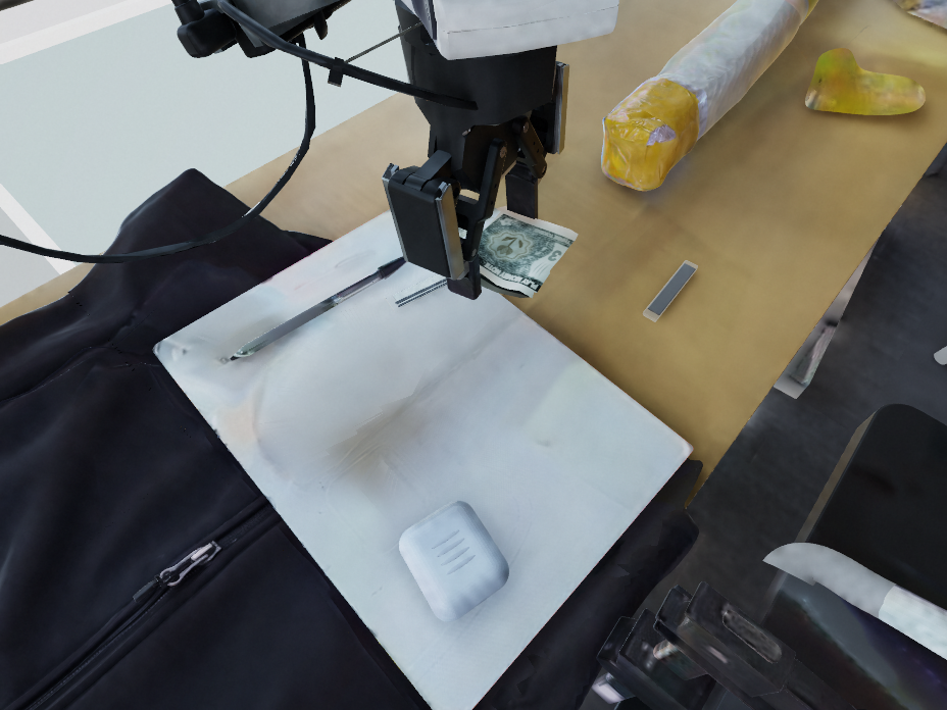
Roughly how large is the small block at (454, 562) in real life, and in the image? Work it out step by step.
Physical size ≈ 5.1 cm
Opposite edges: (426, 517), (480, 603)
Size in pixels = √((480 − 426)² + (603 − 517)²) = 102 px
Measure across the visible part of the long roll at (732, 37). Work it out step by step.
Physical size ≈ 7.5 cm
Opposite edges: (714, 20), (766, 69)
Size in pixels = √((766 − 714)² + (69 − 20)²) = 71 px
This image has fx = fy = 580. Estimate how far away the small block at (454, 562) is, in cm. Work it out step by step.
Depth = focal length × physical size / size in pixels = 580 × 5.1 / 102 = 29.0 cm
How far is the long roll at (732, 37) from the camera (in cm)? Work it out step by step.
Depth = focal length × physical size / size in pixels = 580 × 7.5 / 71 = 61.3 cm
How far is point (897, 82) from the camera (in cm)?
61.8
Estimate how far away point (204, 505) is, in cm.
33.7
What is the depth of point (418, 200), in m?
0.270
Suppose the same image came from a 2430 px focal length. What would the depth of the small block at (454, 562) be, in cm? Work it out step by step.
Depth = focal length × physical size / size in pixels = 2430 × 5.1 / 102 = 121.5 cm
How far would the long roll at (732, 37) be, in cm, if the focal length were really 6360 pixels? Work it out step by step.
Depth = focal length × physical size / size in pixels = 6360 × 7.5 / 71 = 671.8 cm
